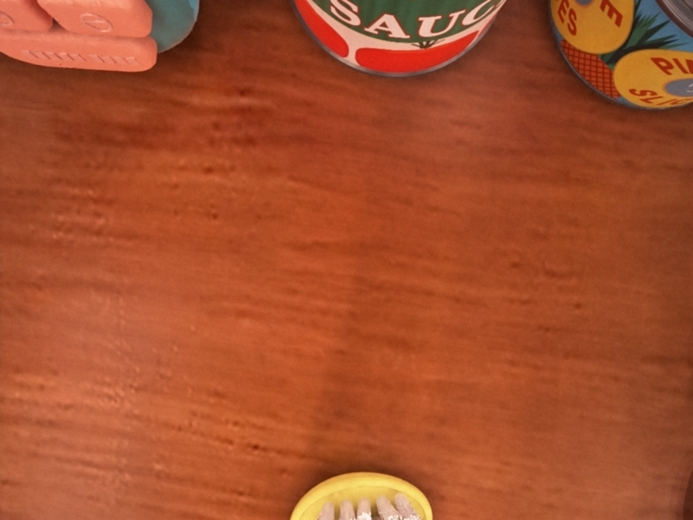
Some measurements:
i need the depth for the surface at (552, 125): It's about 19.0 cm away.
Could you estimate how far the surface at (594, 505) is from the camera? Roughly 19.5 cm.
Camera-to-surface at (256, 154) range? 18.9 cm, roughly.
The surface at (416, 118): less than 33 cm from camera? Yes.
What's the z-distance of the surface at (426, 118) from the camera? I'd estimate 18.9 cm.
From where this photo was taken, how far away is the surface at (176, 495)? Close to 19.2 cm.
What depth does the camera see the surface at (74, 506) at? It's roughly 19.2 cm from the lens.
